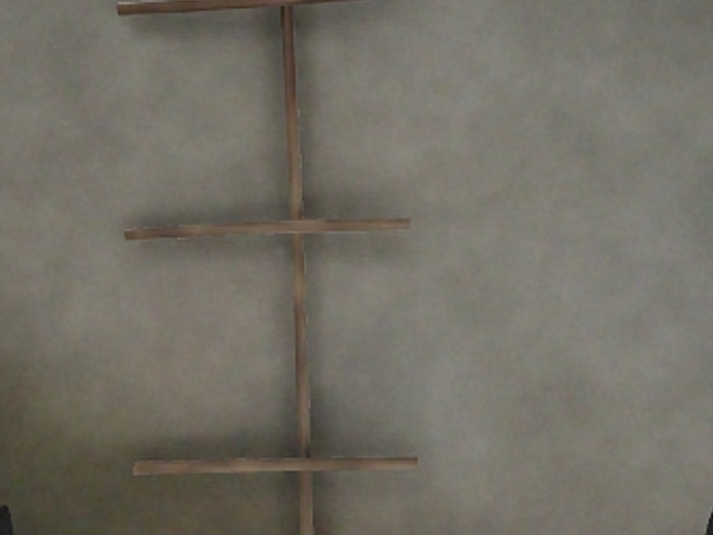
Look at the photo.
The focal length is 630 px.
- What is the direct line distance between point (307,388) and point (407,223)?
Options: 0.047 metres | 0.099 metres | 0.208 metres | 0.022 metres
- 0.047 metres
- What depth would a depth sensor at the camera report for point (307,388)?
Options: 0.082 metres | 0.154 metres
- 0.154 metres
- What depth would a depth sensor at the camera report for point (296,193)?
Options: 0.292 metres | 0.154 metres
- 0.154 metres
- Range to point (302,369)?
Options: 0.284 metres | 0.154 metres
- 0.154 metres
- Estimate the true distance between point (159,234) and point (302,369).
Options: 0.376 metres | 0.095 metres | 0.048 metres | 0.190 metres
- 0.048 metres
- Camera distance of point (339,459)?
Options: 0.151 metres | 0.100 metres
- 0.151 metres
- Find the distance between point (159,234) and the camera.
Options: 0.151 metres | 0.263 metres
- 0.151 metres
- How far away from the viewer does point (339,463) sit?
Options: 0.151 metres | 0.092 metres
- 0.151 metres
